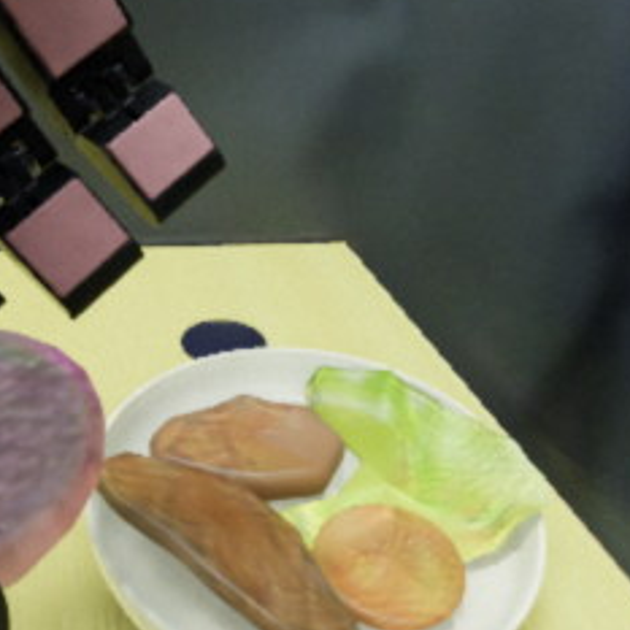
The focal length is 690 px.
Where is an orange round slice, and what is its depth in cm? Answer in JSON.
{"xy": [401, 547], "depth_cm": 31.5}
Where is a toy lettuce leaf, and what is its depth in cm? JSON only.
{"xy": [428, 482], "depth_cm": 36.1}
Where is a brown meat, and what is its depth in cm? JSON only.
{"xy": [201, 531], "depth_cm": 28.8}
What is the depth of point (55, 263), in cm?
17.5
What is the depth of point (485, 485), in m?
0.34
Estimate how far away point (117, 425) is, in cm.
34.5
